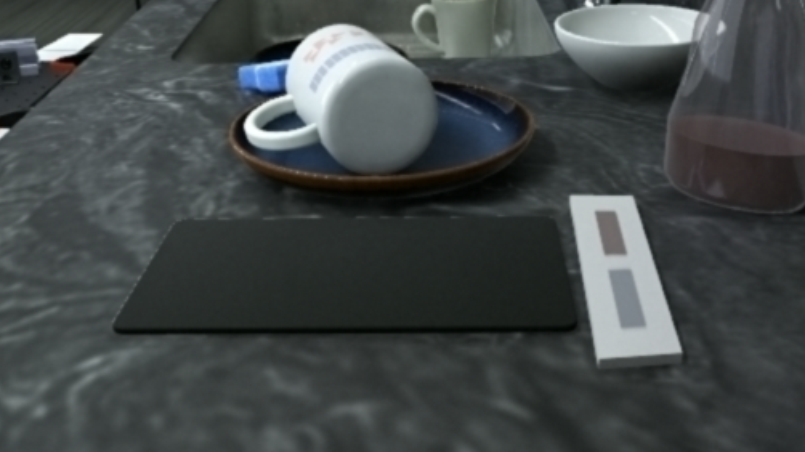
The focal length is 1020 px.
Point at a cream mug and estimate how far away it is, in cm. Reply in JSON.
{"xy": [475, 24], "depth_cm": 138.0}
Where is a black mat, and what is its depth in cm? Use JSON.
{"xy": [464, 268], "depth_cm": 57.0}
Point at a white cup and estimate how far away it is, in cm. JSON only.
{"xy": [361, 100], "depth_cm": 66.2}
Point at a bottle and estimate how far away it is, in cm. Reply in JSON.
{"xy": [719, 124], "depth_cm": 63.2}
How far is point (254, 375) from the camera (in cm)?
48.3
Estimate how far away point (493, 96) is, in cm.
79.4
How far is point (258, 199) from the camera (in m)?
0.68
